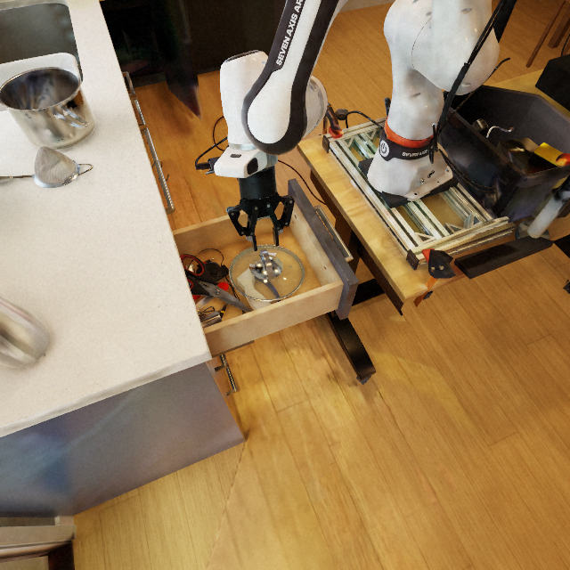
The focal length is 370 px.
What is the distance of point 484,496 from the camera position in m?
1.29

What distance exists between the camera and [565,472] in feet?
4.36

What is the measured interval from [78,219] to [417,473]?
1329 mm

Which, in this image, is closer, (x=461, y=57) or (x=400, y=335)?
(x=461, y=57)

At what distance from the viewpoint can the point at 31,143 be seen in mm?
879

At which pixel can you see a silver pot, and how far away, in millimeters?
(31,99), 888 millimeters

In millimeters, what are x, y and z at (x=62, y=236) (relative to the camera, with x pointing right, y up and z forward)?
(-436, 95, 728)

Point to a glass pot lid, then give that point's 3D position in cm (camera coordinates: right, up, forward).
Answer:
(280, 272), at (-1.1, 2.9, 83.0)

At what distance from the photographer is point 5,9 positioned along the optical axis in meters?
1.30

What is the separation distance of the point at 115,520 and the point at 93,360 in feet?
3.20

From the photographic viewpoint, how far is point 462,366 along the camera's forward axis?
1538 mm

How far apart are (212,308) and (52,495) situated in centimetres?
69.4

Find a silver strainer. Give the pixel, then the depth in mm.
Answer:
(46, 165), 771 mm

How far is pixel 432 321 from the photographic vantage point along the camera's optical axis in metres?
1.65

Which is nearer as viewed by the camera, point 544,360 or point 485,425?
point 485,425

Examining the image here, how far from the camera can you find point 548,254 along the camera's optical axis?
6.066 feet

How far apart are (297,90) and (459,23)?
1.105ft

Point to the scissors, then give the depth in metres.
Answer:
(226, 297), 0.816 metres

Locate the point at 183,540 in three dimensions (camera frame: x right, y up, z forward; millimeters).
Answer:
(-332, -838, 1220)

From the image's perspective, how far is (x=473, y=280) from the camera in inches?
69.43
